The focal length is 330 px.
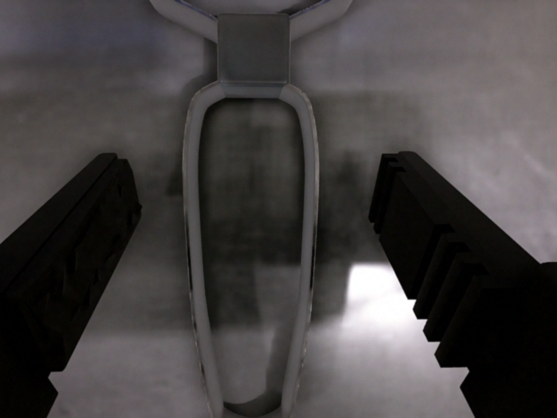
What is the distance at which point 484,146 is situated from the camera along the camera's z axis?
8.7cm

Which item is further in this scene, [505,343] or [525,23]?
[525,23]

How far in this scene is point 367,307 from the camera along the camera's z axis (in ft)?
0.30

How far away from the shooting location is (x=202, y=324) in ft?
0.26

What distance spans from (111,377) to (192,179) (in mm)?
61

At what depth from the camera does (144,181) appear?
0.08 metres

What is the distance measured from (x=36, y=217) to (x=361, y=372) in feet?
0.29

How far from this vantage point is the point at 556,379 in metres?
0.03

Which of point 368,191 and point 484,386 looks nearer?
point 484,386

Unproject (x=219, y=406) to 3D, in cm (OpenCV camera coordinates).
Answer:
(-1.5, 5.1, 8.4)

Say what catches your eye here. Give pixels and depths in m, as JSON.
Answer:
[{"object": "grey peeler", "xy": [255, 34], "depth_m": 0.065}]

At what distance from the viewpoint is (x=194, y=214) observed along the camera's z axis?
0.08m

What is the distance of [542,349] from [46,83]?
0.338ft

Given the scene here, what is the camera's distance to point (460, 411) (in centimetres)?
9.8

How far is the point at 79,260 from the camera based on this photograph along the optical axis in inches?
1.85

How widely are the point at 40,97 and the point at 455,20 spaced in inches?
4.03

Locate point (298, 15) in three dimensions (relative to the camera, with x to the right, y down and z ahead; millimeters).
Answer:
(4, -39, 66)

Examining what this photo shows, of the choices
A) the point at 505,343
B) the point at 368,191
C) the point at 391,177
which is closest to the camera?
the point at 505,343
